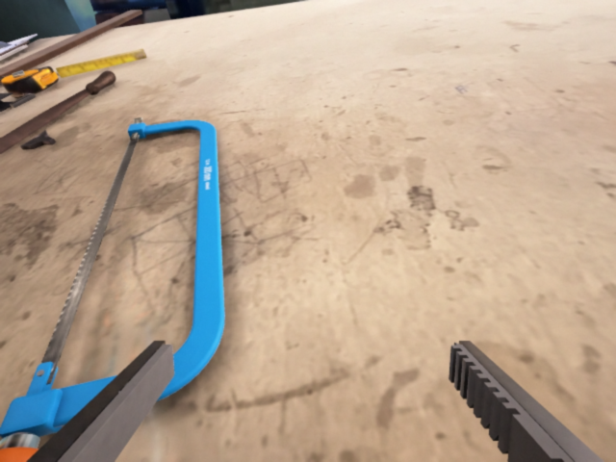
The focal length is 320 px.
Q1. what depth is the small dark grey bracket at (37, 141) at
A1. 17 in.

Q2. What's the camera depth reading for the white papers at (12, 49)?
A2. 35 in.

Q3. Does the camera see the blue hacksaw at (16, 427) from a shorter distance than the orange tape measure at (15, 83)? Answer yes or no.
A3. Yes.

Q4. How far into the scene is pixel (329, 233), counting from the camera?
A4. 10 in.

Q5. Estimate the extra distance from the camera to pixel (333, 23) compared with pixel (406, 252).
A5. 20 in.

Q6. Checking: how far is pixel (414, 141) from my camera right now?
A6. 13 in.

Q7. How far from the camera would you say pixel (206, 2) is?
A7. 53 in.

Q8. Give the depth of pixel (2, 431) relative to the camera.
A8. 6 in.

